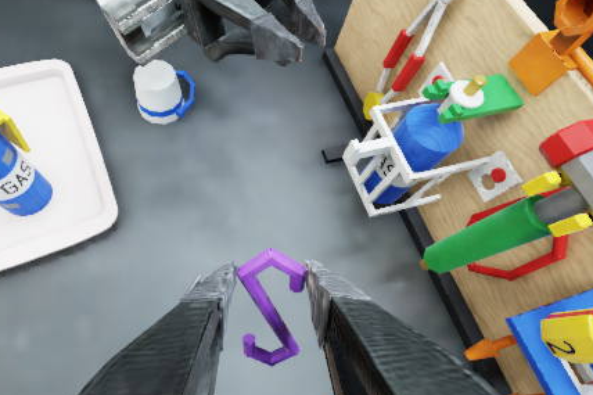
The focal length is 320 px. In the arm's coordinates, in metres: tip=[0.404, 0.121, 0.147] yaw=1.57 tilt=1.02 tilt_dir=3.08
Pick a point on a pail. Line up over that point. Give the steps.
Pail: pixel (168, 107)
Where the gripper would land: (239, 315)
Gap right in the picture ≈ -0.080 m
Gap up in the picture ≈ 0.212 m
Picture right, in the arm's axes = (cos(yaw), sin(yaw)) = (cos(1.57), sin(1.57)) = (0.001, 1.000)
Picture up, in the arm's axes = (-sin(yaw), cos(yaw)) = (-1.000, 0.001)
Move = gap right × picture right + gap up × picture up = -0.080 × (0.001, 1.000) + 0.212 × (-1.000, 0.001) = (-0.212, -0.080) m
Target = tip + move = (0.404, 0.121) + (-0.212, -0.080) = (0.192, 0.041) m
Length of the move = √((-0.212)² + (-0.080)²) = 0.227 m
Lined up before moving (within 0.02 m)? 0.227 ≥ 0.02, so no
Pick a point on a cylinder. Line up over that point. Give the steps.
Cylinder: pixel (24, 190)
Where the gripper would land: (239, 315)
Gap right in the picture ≈ -0.188 m
Gap up in the picture ≈ 0.097 m
Picture right, in the arm's axes = (cos(yaw), sin(yaw)) = (cos(1.57), sin(1.57)) = (0.001, 1.000)
Picture up, in the arm's axes = (-sin(yaw), cos(yaw)) = (-1.000, 0.001)
Move = gap right × picture right + gap up × picture up = -0.188 × (0.001, 1.000) + 0.097 × (-1.000, 0.001) = (-0.097, -0.188) m
Target = tip + move = (0.404, 0.121) + (-0.097, -0.188) = (0.307, -0.067) m
Length of the move = √((-0.097)² + (-0.188)²) = 0.212 m
Lined up before moving (within 0.02 m)? 0.212 ≥ 0.02, so no
